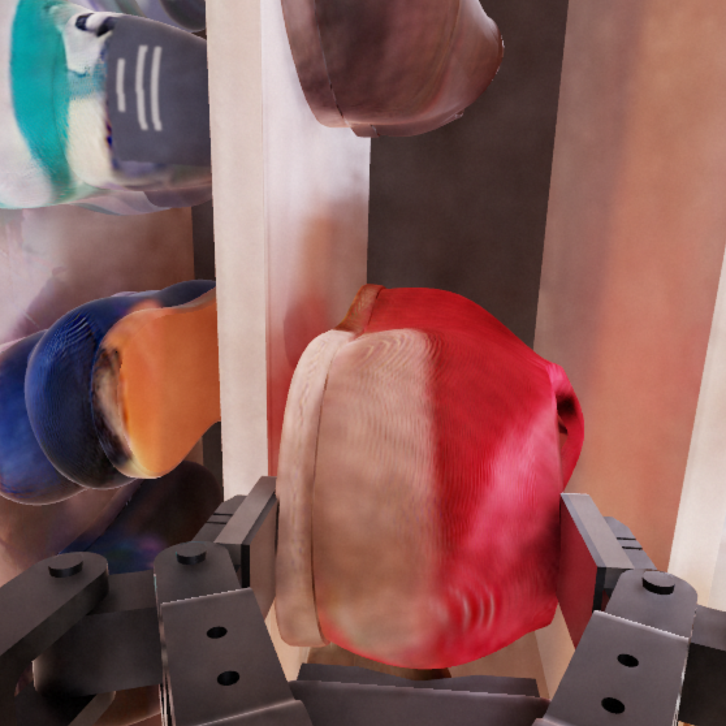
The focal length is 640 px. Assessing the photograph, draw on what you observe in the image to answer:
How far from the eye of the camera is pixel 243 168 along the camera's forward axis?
0.210 metres

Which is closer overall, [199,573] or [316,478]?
[199,573]

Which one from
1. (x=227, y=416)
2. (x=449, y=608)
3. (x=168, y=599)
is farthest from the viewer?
(x=227, y=416)

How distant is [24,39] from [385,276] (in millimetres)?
340

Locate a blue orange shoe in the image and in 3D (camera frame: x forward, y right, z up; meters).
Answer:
[115, 388], at (0.273, -0.103, -0.011)

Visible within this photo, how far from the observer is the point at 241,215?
0.702ft

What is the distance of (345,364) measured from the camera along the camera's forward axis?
0.155 m

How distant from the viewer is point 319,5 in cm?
21.9

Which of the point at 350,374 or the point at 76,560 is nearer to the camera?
the point at 76,560

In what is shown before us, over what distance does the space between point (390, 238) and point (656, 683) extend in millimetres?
492

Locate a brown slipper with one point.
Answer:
(380, 65)

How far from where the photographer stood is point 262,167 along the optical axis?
210 mm

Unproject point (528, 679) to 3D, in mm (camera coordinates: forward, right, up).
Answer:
(82, 22, -42)

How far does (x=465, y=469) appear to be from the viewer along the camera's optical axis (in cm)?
13.3

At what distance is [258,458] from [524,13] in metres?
0.425

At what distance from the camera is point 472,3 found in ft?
0.932

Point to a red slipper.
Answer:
(393, 557)

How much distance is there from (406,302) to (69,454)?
0.511ft

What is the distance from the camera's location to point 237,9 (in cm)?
19.9

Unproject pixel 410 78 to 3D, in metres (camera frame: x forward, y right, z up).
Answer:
(0.256, 0.019, 0.113)
